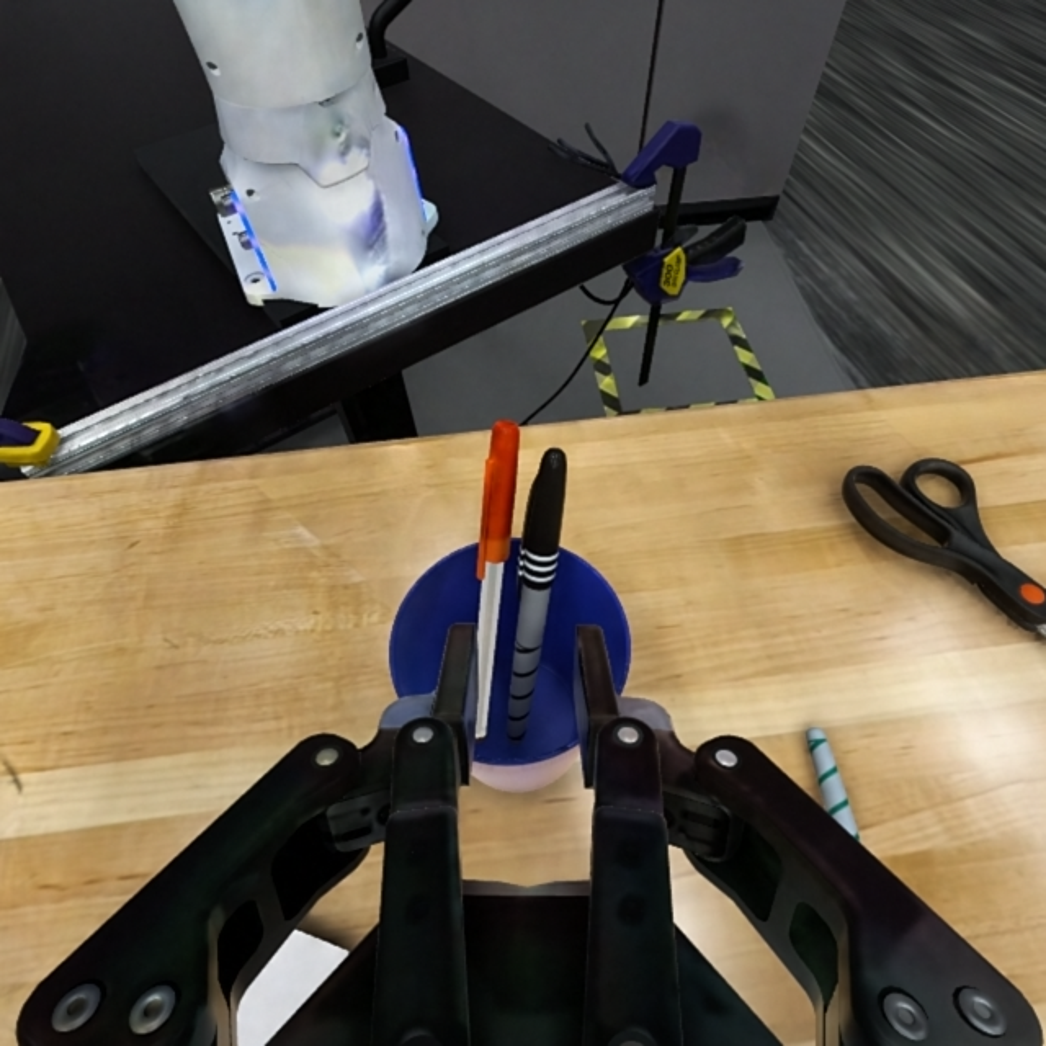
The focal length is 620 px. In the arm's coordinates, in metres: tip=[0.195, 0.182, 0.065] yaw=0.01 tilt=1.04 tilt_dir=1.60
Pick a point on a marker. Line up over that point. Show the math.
Marker: at (837, 791)
Going straight down, the gripper lands at: (531, 755)
Error right in the picture ~ 0.128 m
Error up in the picture ~ -0.015 m
Picture right, in the arm's axes = (cos(yaw), sin(yaw)) = (cos(0.01), sin(0.01)) = (1.000, 0.010)
Picture up, in the arm's axes = (-sin(yaw), cos(yaw)) = (-0.010, 1.000)
Move = error right * picture right + error up * picture up = 0.128 * (1.000, 0.010) + (-0.015) * (-0.010, 1.000) = (0.128, -0.014) m
Target = tip + move = (0.195, 0.182) + (0.128, -0.014) = (0.323, 0.168) m
Length of the move = sqrt(0.128**2 + (-0.014)**2) = 0.129 m
Lined up already (within 0.02 m)? 0.129 >= 0.02, so no
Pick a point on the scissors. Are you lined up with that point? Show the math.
Scissors: at (976, 559)
Going straight down, the gripper lands at: (531, 755)
Error right in the picture ~ 0.223 m
Error up in the picture ~ 0.091 m
Picture right, in the arm's axes = (cos(yaw), sin(yaw)) = (cos(0.01), sin(0.01)) = (1.000, 0.010)
Picture up, in the arm's axes = (-sin(yaw), cos(yaw)) = (-0.010, 1.000)
Move = error right * picture right + error up * picture up = 0.223 * (1.000, 0.010) + 0.091 * (-0.010, 1.000) = (0.222, 0.093) m
Target = tip + move = (0.195, 0.182) + (0.222, 0.093) = (0.417, 0.275) m
Length of the move = sqrt(0.222**2 + 0.093**2) = 0.241 m
Lined up (within 0.02 m)? 0.241 >= 0.02, so no
